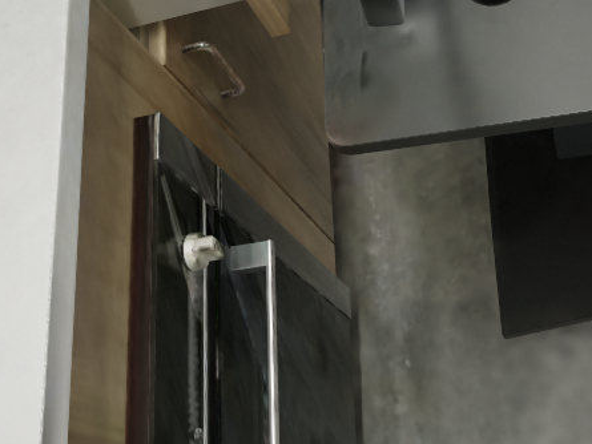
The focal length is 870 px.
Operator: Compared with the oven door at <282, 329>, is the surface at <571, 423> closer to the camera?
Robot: no
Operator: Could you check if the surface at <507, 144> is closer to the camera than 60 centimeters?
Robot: no
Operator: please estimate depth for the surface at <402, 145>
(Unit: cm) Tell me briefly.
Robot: Approximately 67.6 centimeters.
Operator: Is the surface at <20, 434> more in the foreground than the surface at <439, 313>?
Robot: yes
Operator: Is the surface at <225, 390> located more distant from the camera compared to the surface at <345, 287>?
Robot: no
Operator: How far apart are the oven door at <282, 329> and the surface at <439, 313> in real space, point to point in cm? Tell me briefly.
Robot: Approximately 45.8 centimeters.
